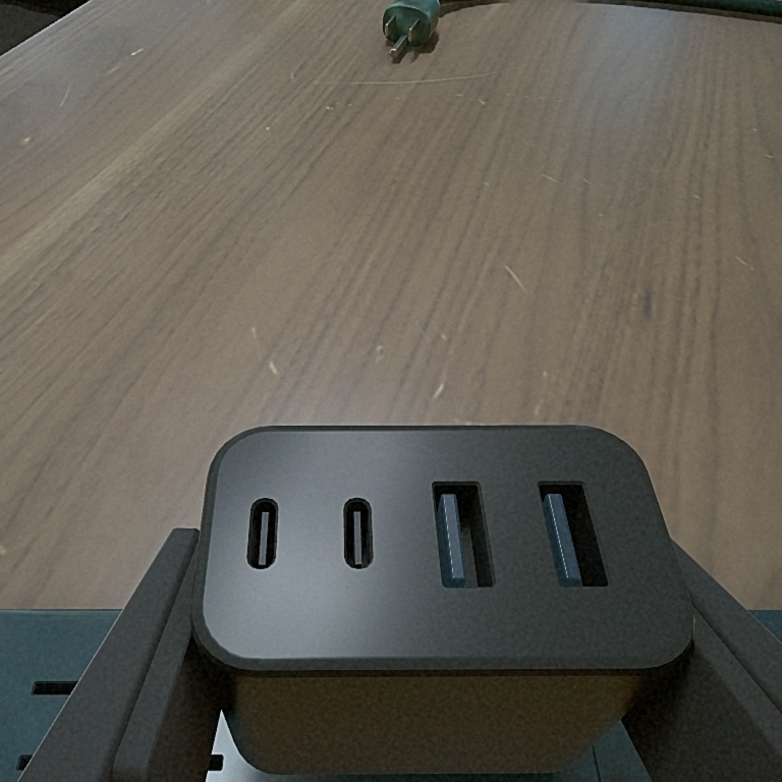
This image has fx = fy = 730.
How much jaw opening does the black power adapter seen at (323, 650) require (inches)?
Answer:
Best guess: 2.1 in.
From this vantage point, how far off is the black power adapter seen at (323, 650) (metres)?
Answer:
The depth is 0.073 m.
